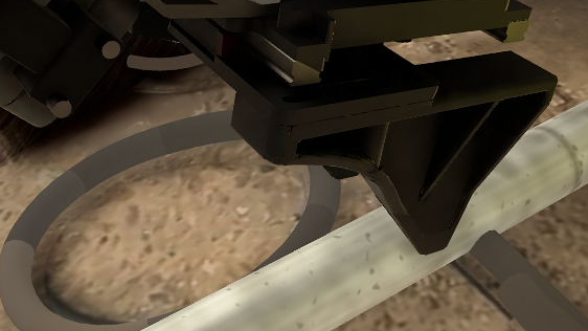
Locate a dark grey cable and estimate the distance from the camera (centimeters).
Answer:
(23,300), 31.6 centimeters

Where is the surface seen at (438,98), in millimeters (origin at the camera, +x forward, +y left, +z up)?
(211, -38, 18)

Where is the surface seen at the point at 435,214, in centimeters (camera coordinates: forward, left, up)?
(27.0, -4.8, -1.6)

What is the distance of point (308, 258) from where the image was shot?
0.971ft

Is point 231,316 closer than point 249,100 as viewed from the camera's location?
No

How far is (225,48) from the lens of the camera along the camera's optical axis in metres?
0.199

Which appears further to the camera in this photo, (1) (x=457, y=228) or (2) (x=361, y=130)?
(1) (x=457, y=228)

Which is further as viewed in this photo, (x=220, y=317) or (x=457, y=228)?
(x=457, y=228)

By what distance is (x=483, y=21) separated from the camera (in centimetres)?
22.2

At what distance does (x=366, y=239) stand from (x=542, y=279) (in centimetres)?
6.9

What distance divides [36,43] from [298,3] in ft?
0.199

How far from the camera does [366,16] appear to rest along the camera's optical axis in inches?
7.73

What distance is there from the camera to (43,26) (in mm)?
168

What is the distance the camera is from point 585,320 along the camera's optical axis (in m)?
0.289

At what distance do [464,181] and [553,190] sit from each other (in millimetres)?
84

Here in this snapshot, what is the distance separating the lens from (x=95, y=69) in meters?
0.178

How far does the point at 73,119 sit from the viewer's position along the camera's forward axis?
434mm

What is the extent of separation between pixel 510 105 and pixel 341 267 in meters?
0.087
